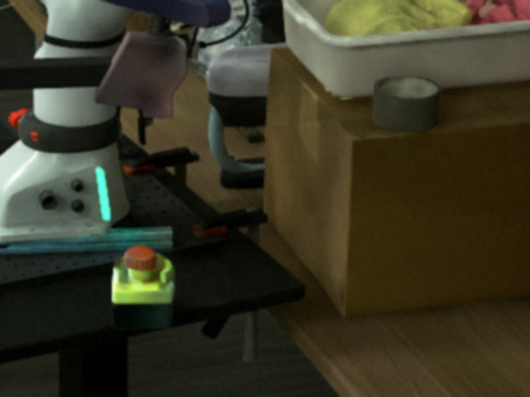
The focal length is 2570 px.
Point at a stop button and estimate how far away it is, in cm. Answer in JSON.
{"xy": [137, 298], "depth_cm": 321.0}
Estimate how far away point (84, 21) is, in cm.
326.5
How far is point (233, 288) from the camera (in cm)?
334.3
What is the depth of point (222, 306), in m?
3.30
